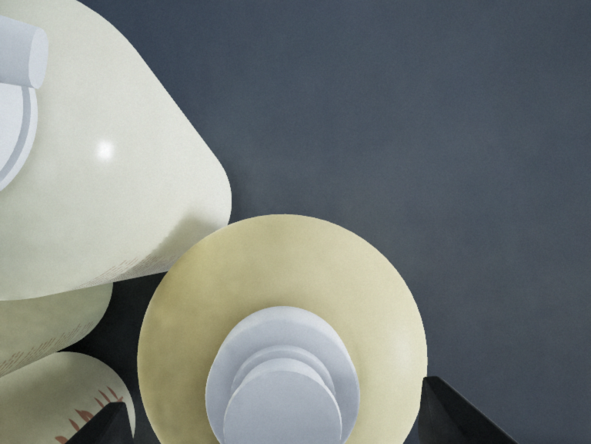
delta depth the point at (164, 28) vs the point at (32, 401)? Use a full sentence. How much farther the point at (164, 28) is than the point at (32, 401) from the camera: 7.9 cm.
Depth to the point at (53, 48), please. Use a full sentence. The point at (53, 48) is at a depth of 9.4 cm.
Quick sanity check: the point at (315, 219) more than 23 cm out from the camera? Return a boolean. False
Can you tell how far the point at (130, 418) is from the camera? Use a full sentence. Looking through the camera, the point at (130, 418) is about 24.3 cm away.
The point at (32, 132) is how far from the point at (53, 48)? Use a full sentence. The straight-line distance between the point at (53, 48) and the point at (32, 132) is 1.5 cm.
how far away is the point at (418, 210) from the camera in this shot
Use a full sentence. The camera depth at the point at (418, 210) is 26.2 cm.
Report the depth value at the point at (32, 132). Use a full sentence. The point at (32, 132) has a depth from the camera of 8.8 cm.
